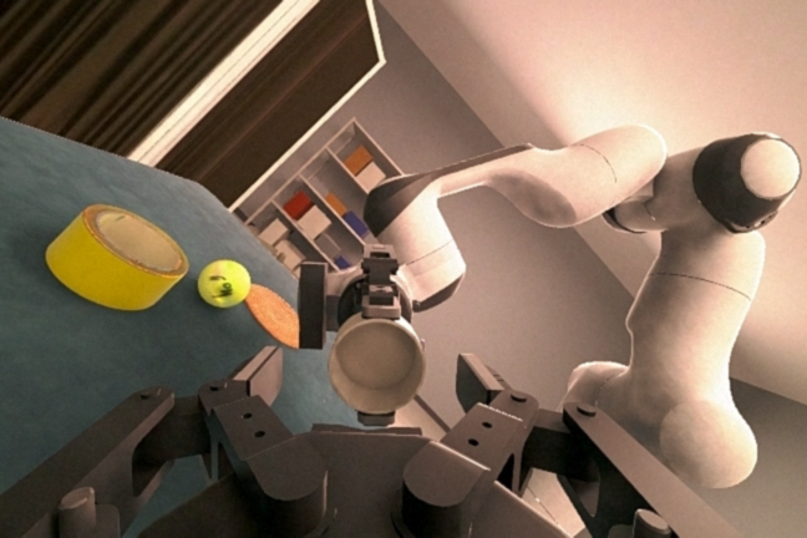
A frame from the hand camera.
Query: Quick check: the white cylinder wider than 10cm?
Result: No.
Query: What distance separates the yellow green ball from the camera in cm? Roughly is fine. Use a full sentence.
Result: Measured from the camera, the yellow green ball is 38cm away.
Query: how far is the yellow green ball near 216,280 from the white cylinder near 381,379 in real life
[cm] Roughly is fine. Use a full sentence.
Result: As the crow flies, the white cylinder near 381,379 to the yellow green ball near 216,280 is 29cm.
